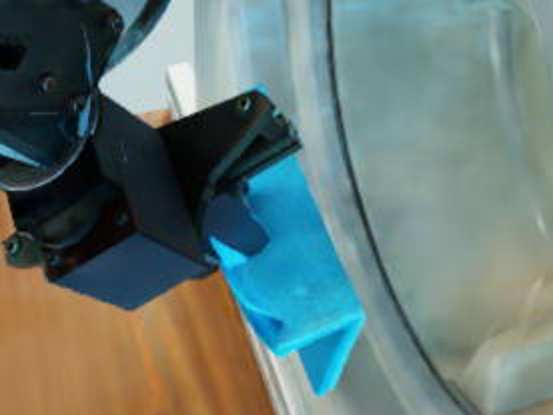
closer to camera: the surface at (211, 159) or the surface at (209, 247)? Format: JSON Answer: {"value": "surface at (211, 159)"}
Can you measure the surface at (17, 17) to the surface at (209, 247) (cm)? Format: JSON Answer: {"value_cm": 13.8}
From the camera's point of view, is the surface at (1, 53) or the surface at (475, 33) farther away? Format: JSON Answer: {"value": "surface at (475, 33)"}
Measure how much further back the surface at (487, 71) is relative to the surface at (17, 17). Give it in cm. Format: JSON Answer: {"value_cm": 22.4}
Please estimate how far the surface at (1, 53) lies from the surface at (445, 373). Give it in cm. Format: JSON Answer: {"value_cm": 23.5}
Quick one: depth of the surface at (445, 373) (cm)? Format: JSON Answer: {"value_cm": 38.3}
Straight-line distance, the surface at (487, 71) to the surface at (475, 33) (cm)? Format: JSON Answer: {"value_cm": 2.0}
